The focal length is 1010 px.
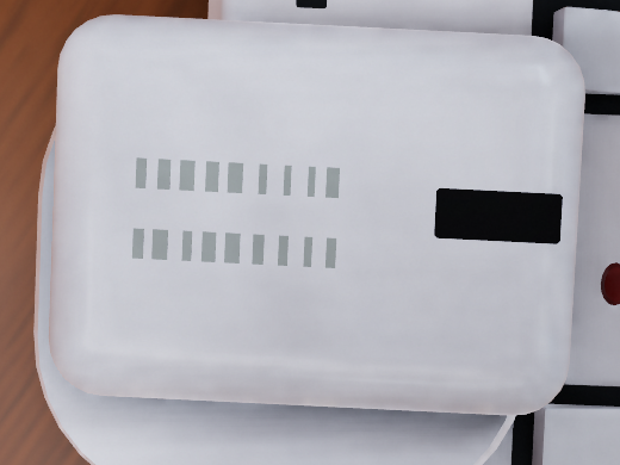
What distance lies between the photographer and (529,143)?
0.099 m

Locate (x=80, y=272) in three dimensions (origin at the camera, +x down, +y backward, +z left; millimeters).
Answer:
(4, -103, 23)

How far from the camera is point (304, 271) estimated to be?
0.101 meters

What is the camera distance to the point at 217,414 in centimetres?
11.6

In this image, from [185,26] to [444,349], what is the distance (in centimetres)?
4.2

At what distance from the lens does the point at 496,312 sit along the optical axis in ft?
0.328

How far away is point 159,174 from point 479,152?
0.032 metres

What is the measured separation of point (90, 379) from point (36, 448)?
75 mm

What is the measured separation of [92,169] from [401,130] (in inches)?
1.22

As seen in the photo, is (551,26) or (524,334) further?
(551,26)

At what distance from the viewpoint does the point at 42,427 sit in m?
0.172

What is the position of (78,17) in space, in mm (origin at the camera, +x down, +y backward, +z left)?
(-35, -171, 38)

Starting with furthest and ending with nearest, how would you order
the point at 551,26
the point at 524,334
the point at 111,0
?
the point at 111,0, the point at 551,26, the point at 524,334

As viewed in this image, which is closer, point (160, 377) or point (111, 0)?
point (160, 377)

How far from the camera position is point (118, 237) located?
4.04 inches

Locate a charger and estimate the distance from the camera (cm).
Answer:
(241, 360), 10.2 cm

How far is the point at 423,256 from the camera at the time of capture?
0.329 feet

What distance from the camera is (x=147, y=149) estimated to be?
102 mm
